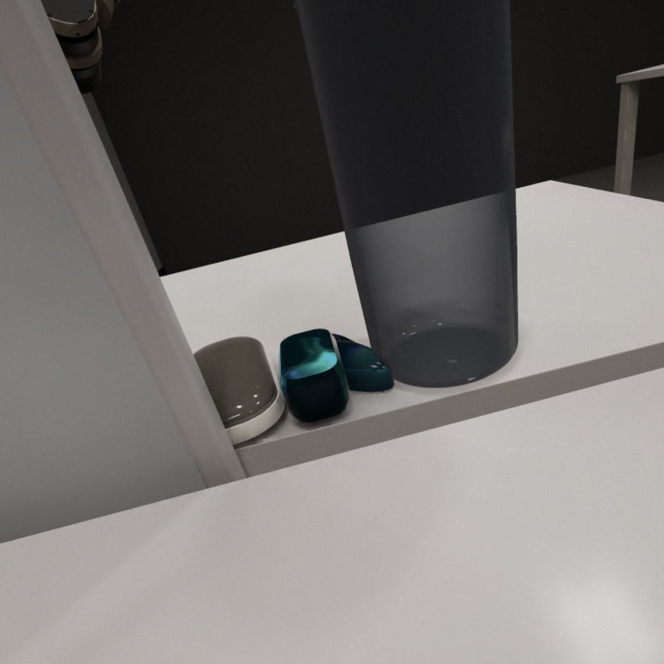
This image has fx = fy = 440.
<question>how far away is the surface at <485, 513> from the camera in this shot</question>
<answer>Maybe 13.9 centimetres.</answer>
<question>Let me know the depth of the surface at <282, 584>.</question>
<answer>Estimated at 13.3 centimetres.</answer>
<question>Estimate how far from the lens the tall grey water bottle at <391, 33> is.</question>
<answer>It's 14.5 centimetres away.</answer>
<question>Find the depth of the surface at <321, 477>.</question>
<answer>It's roughly 17.1 centimetres from the lens.</answer>
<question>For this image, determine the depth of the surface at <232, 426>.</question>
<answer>20.0 centimetres from the camera.</answer>
